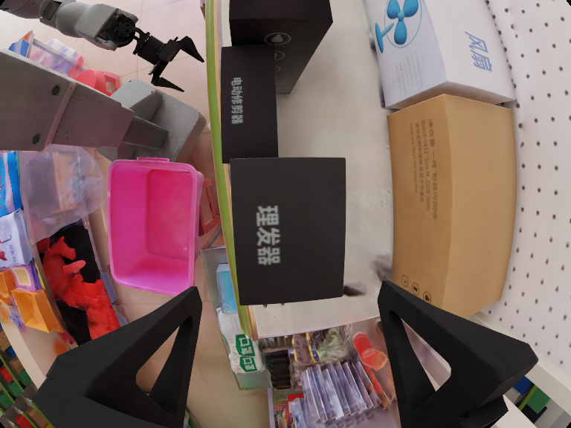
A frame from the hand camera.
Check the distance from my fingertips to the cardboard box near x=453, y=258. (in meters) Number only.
0.198
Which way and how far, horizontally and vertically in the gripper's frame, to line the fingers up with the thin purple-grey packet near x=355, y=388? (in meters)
0.127 to the right, 0.357 down
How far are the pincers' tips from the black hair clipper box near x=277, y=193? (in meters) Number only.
0.052
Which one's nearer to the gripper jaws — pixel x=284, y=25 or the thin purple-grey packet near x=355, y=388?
pixel x=284, y=25
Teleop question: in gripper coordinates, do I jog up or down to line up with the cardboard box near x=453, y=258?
down
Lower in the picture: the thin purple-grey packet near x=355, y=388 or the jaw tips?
the thin purple-grey packet near x=355, y=388
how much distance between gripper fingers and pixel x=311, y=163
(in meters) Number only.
0.068
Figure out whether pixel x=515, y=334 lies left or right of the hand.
right
